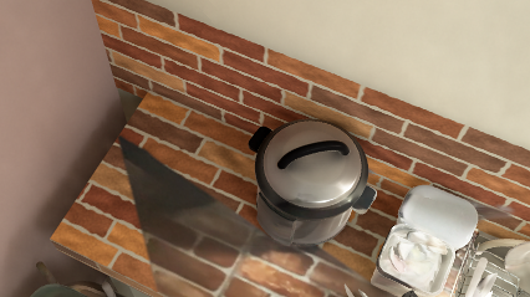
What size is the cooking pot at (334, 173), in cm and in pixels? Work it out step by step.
Real size ≈ 30.5 cm
Opposite edges: (306, 119), (321, 243)
Size in the image = √((321 - 306)² + (243 - 119)²) = 125 px
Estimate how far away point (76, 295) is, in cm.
176.0
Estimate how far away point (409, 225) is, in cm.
147.7
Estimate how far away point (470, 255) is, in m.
1.63
